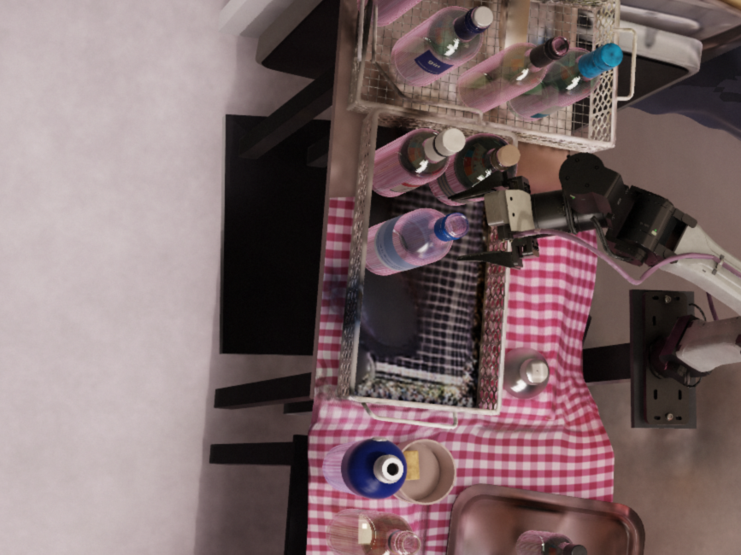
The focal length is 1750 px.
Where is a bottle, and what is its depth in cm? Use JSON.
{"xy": [429, 45], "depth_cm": 240.5}
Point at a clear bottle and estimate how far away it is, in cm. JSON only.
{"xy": [406, 242], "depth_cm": 231.6}
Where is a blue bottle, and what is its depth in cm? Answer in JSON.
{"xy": [356, 466], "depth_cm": 233.6}
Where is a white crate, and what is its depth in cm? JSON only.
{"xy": [577, 142], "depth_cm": 255.1}
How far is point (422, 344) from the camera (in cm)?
252.5
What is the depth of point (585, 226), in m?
2.197
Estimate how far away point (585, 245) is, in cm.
206.4
